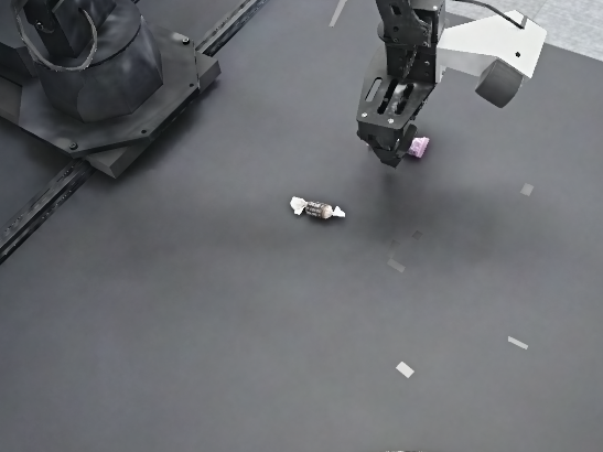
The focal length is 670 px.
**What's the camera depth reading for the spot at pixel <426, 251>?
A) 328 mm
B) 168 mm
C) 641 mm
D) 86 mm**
C

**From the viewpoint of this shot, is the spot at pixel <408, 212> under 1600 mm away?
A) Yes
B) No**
A

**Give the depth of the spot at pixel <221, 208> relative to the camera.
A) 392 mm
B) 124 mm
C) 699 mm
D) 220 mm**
C

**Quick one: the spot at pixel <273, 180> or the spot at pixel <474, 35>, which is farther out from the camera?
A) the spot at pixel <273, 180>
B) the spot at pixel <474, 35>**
A

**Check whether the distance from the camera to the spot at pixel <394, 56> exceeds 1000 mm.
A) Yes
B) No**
B

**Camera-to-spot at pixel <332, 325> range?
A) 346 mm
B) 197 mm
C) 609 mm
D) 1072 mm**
C

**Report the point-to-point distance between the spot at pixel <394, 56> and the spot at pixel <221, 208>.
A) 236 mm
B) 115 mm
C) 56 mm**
A

